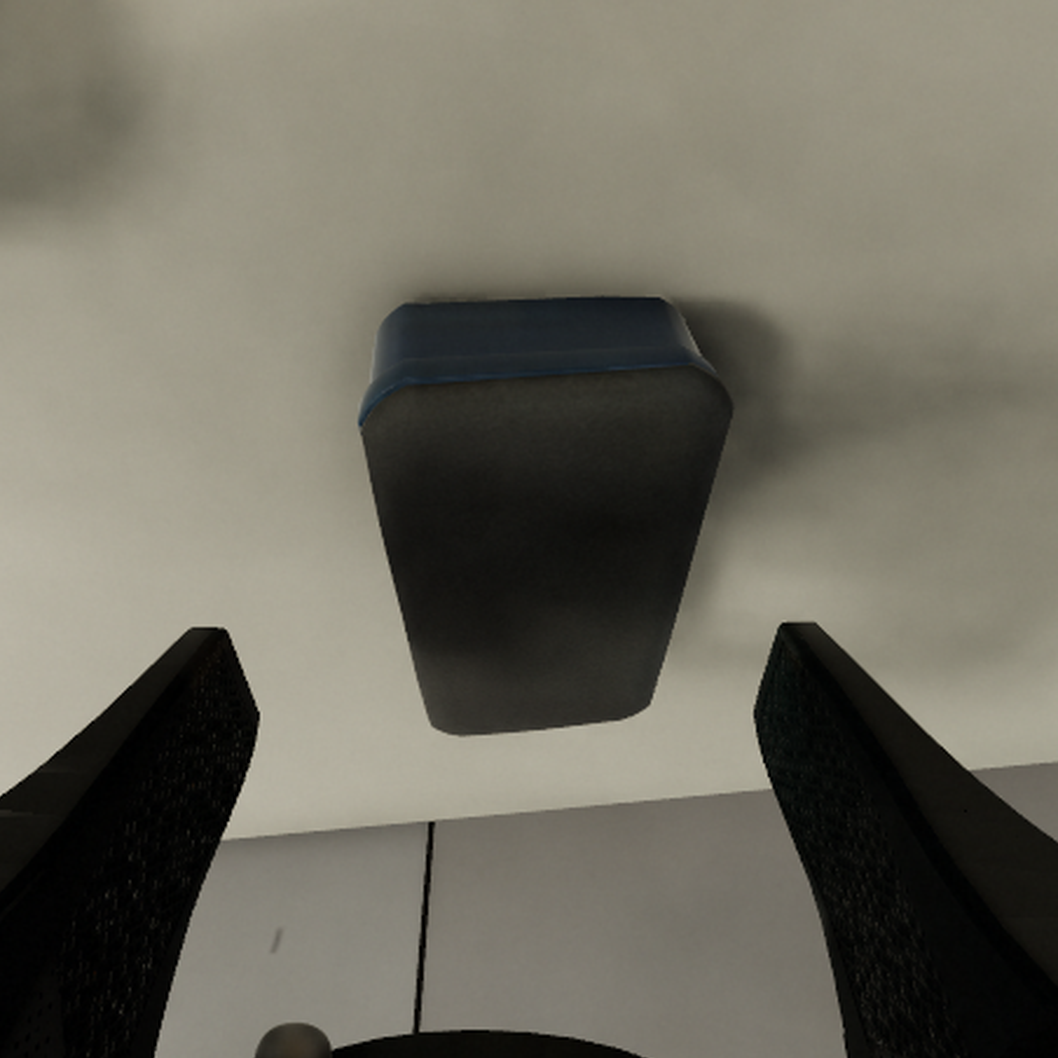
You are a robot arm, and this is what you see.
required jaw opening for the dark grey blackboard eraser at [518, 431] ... 2.1 inches.
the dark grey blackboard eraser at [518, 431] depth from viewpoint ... 4.4 inches.
